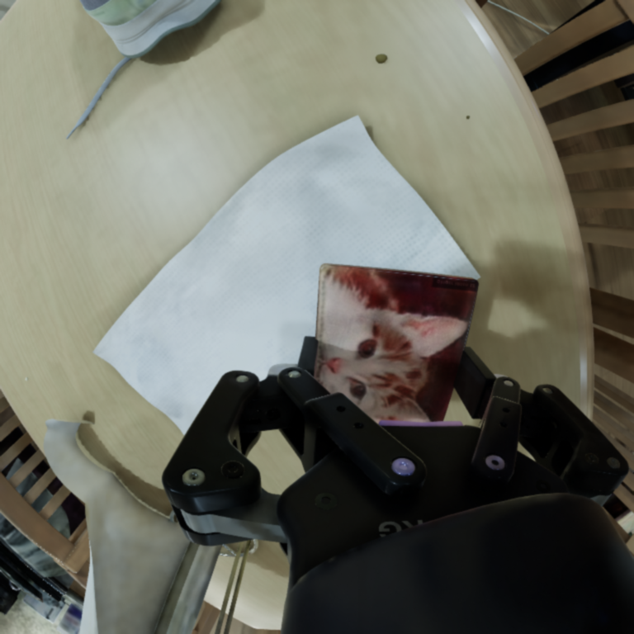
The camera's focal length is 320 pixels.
Q1. How far off is the chair at <547, 53> from the hand's fingertips?
A: 22.1 cm
B: 35.9 cm
A1. B

